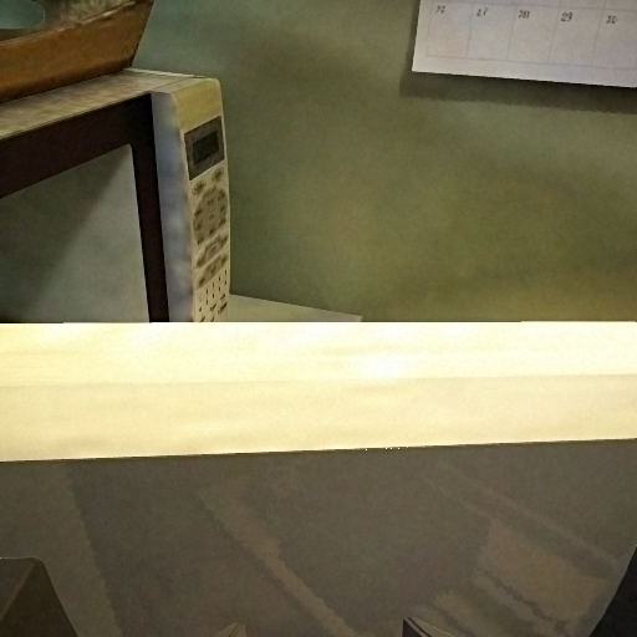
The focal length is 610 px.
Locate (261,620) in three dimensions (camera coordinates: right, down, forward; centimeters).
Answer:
(-2.1, 11.3, 22.6)

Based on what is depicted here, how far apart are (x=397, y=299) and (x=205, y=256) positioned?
0.28m

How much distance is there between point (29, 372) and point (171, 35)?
2.038ft

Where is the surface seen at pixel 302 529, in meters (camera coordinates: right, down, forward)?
(-0.005, 0.072, 0.206)

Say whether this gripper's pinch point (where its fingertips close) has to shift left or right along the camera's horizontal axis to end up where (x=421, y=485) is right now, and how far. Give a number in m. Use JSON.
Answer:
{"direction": "right", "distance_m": 0.033}

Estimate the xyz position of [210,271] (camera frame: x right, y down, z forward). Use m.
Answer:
(-0.110, -0.048, 0.618)

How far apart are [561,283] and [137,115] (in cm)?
50.7

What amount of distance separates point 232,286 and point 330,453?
0.66 metres

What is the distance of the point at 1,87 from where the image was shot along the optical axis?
41.8cm

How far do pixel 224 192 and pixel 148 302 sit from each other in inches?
5.42

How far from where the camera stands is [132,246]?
0.54 metres

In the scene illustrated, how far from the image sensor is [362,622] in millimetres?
234

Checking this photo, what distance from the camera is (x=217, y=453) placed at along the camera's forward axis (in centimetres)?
18.8

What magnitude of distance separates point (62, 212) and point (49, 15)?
19.6 centimetres

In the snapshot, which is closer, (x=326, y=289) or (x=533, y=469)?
(x=533, y=469)

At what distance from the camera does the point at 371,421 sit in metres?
0.19

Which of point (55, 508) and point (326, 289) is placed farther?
point (326, 289)

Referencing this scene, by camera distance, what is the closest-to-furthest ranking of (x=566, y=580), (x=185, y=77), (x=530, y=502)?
(x=530, y=502)
(x=566, y=580)
(x=185, y=77)

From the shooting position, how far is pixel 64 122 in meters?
0.41

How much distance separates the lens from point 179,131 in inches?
20.14

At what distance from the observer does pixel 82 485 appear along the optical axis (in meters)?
0.19

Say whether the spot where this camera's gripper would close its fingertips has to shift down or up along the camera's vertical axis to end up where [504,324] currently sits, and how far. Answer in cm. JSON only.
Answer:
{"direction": "up", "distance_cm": 7.5}

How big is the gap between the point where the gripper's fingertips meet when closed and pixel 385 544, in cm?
7.2

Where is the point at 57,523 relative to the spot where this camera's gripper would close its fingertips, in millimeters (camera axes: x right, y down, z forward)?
(-84, -12, 45)

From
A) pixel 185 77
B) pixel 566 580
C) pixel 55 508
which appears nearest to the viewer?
pixel 55 508

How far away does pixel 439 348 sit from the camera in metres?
0.18

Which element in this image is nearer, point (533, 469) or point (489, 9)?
point (533, 469)
